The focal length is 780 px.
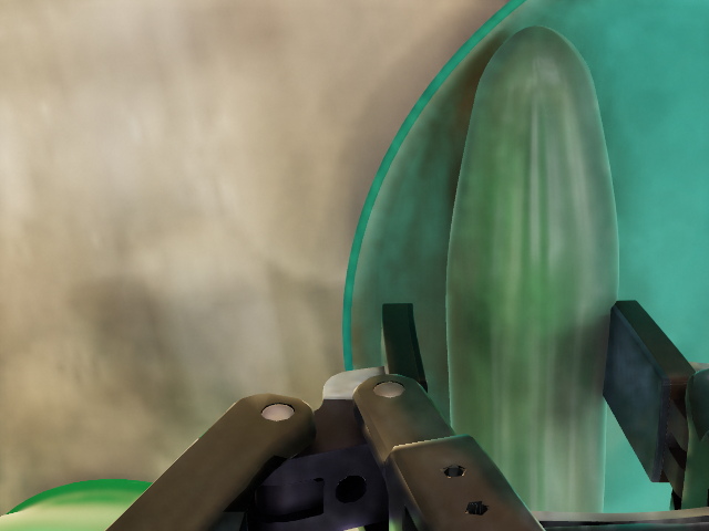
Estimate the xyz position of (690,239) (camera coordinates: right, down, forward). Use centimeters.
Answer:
(8.0, -0.6, 18.6)

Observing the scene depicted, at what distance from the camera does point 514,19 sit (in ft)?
0.530

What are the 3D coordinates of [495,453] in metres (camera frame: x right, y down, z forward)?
(0.031, 0.041, 0.171)

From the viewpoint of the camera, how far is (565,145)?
0.150 metres

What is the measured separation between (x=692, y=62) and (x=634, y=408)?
79 mm

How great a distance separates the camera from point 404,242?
188 mm

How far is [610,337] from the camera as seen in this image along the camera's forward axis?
0.163 meters

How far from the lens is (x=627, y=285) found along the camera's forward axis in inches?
7.48

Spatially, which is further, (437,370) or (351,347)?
(437,370)

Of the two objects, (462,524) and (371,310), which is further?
(371,310)

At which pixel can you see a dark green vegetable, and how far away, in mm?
(527,225), 152 mm

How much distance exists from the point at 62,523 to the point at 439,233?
0.105 meters

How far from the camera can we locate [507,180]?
0.152 meters

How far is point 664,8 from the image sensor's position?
0.553 ft

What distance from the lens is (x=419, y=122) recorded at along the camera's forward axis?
165 millimetres

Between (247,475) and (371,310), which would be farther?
(371,310)

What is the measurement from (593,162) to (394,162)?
0.041m

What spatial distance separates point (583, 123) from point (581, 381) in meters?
0.054
